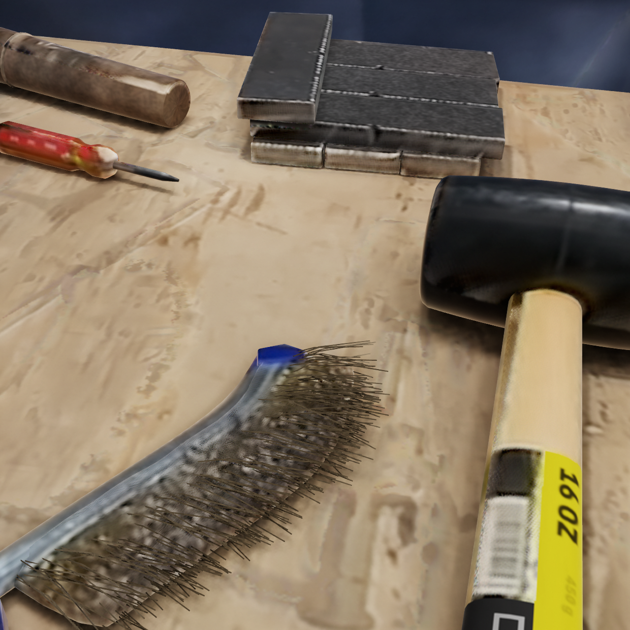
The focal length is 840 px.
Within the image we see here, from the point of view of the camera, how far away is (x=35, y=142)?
17.80 inches

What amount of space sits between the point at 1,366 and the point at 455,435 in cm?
17.6

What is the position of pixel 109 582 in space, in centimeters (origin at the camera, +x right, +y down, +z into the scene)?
(-5.8, 7.5, 23.6)

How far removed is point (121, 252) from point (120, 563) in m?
0.19

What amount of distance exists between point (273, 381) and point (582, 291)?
0.391ft

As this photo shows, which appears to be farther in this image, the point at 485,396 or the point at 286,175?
the point at 286,175

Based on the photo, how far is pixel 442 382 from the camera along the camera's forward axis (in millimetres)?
327

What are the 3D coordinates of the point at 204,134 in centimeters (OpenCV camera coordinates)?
(-6.5, -10.7, 49.6)

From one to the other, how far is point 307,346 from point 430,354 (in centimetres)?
5.0

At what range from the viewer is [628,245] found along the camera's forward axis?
30.7 centimetres

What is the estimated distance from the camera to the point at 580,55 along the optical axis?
1.963 ft

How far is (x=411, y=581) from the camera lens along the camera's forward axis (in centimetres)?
25.5

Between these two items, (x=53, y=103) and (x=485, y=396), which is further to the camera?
(x=53, y=103)

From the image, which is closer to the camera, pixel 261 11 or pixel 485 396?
pixel 485 396

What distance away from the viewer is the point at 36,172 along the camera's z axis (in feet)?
1.49

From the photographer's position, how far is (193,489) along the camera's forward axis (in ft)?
0.85

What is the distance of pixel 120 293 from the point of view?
0.37 metres
